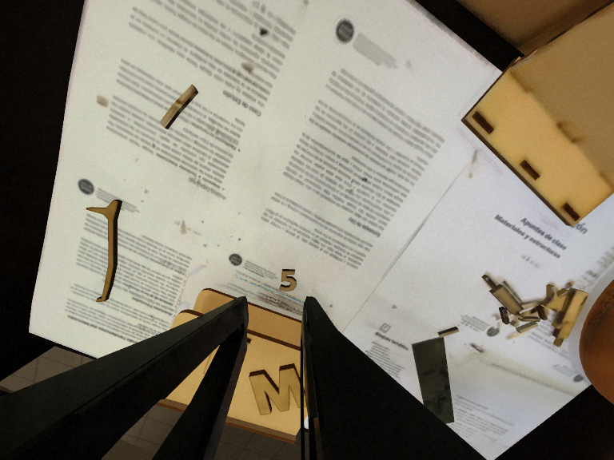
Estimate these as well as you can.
Would the hand remain short of the wooden offcut at <576, 304> following a 0.01 m forward move along its axis? Answer in JSON.
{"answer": true}
What's the remaining forward stroke to pixel <608, 356> in meters? Answer in JSON.
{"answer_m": 0.019}
What lateral correction lines the TCP up with the forked wooden stick in meters? Answer in JSON. Positive means right.
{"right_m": -0.102}
Up or down, in the image from the gripper's camera, to point the fingers at the dark grey rectangular plate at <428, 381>? Answer in JSON.
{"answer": "down"}
What's the planar correction from the current tool axis to pixel <607, 394> in meters? Answer in JSON. Use signs: + is right and up.
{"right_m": 0.227, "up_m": -0.088}
If I'm looking through this camera, how far away is pixel <607, 394> in meters? Answer in JSON.
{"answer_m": 0.126}
the move, not forward, that aims the claw at pixel <608, 356> in meters? Answer in JSON. Count right and up as positive.
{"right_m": 0.209, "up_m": -0.051}
